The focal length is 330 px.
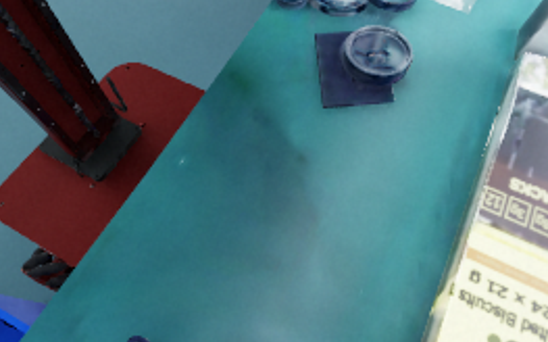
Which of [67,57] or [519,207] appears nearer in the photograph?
[519,207]

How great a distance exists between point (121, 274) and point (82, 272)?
32 millimetres

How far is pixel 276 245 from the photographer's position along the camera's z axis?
10.13 inches

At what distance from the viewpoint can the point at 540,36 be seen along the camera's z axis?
0.342 m

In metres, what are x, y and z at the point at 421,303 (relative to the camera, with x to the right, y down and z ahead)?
(0.111, 0.103, 0.236)

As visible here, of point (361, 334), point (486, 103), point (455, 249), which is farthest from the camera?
point (486, 103)

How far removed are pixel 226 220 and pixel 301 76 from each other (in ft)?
0.564

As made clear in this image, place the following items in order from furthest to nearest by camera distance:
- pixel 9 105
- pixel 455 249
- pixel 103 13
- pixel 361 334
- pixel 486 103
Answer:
pixel 103 13 → pixel 9 105 → pixel 486 103 → pixel 455 249 → pixel 361 334

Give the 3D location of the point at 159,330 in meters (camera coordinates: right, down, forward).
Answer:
(-0.086, 0.120, 0.221)

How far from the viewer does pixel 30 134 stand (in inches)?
48.07

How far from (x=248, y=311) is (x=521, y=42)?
38.1 centimetres

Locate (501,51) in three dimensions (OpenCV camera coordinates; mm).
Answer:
(236, -118, 374)

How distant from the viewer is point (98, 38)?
148.2 centimetres

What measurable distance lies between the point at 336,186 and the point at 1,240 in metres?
1.209

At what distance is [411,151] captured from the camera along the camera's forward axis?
1.008ft

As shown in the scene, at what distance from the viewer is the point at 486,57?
36.9 cm

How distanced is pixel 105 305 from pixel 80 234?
0.551 meters

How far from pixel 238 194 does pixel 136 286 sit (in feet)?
0.362

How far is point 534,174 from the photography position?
271 millimetres

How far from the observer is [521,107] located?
30.7 cm

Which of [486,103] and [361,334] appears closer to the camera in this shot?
[361,334]

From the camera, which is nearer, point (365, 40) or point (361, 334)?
point (361, 334)

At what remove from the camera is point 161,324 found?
8.78 inches
